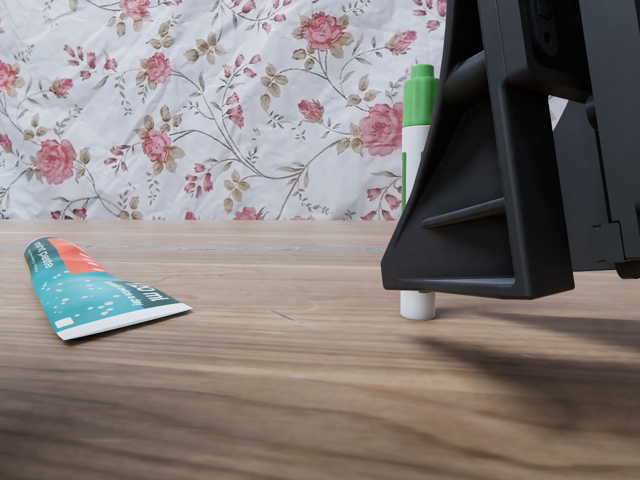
Q: What's the camera depth reading for the point at column 491, row 467 (millimeters)?
A: Estimated at 101 mm.
Q: At what distance from the camera does the point at column 449, row 118 appear (millimeters)?
A: Estimated at 128 mm.
Q: What's the distance from my viewpoint to the point at column 203, row 415 (millimeters)?
A: It's about 125 mm away.
Q: Can you measure the point at column 320, row 290 to the point at column 449, row 118 (millimeters)?
A: Around 153 mm.
Q: The point at column 320, row 290 vs the point at column 415, row 215: is the first one farther from the camera? Write 1 for yes and 0 for no.
A: 1
Q: Judging from the image, how far is the point at column 421, row 45 from the point at column 203, row 415 (millimeters)?
A: Around 632 mm.
Q: Depth comparison between the point at column 129, row 134 and the point at column 421, row 45: which is farther?
A: the point at column 129, row 134
Q: How distant is the point at column 415, row 215 from the point at column 491, row 467 (millimeters)?
A: I get 83 mm.
